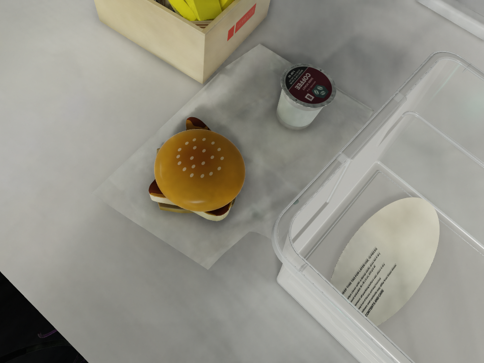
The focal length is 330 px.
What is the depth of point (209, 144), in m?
0.260
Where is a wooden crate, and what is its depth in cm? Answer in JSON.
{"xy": [197, 45], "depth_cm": 29.2}
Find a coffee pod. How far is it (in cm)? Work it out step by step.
Position in the image: (299, 85)
Opposite edges: (277, 117), (323, 70)
Apparent size = √((323 - 277)² + (117 - 70)²) = 66 px
Actual size ≈ 5.9 cm
Depth = focal length · actual size / apparent size = 330 · 5.9 / 66 = 29.5 cm
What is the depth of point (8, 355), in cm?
36.2
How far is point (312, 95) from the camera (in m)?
0.285
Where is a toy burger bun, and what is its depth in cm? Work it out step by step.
Position in the image: (203, 174)
Opposite edges: (154, 170), (245, 170)
Apparent size = 245 - 154 = 91 px
Actual size ≈ 7.0 cm
Depth = focal length · actual size / apparent size = 330 · 7.0 / 91 = 25.4 cm
